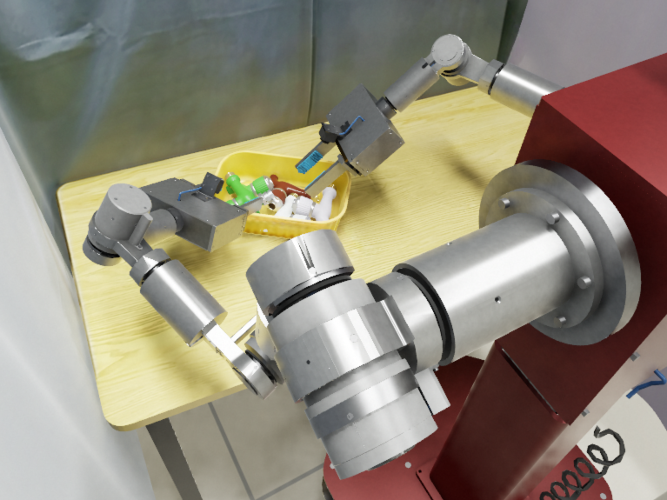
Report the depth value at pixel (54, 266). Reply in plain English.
Around 837mm.
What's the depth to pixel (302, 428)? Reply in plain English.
Approximately 1567mm.
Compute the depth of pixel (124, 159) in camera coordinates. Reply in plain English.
Roughly 1104mm.
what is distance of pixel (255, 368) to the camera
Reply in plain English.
About 651mm.
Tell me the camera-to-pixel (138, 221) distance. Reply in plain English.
Its depth is about 688mm.
